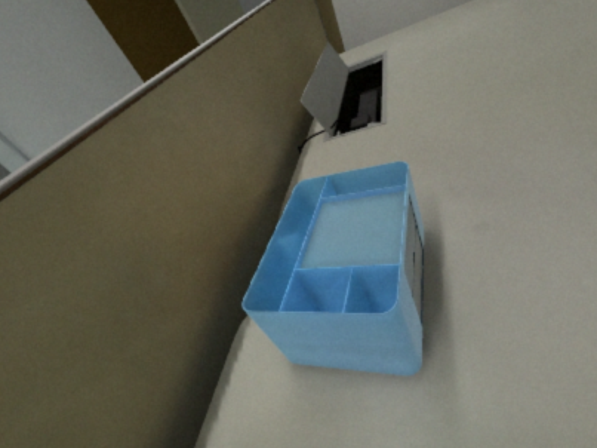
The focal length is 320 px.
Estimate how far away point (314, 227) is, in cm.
34.4
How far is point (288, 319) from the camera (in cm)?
27.1
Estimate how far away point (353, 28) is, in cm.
115.5
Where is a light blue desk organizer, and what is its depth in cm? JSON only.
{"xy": [357, 248], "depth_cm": 29.5}
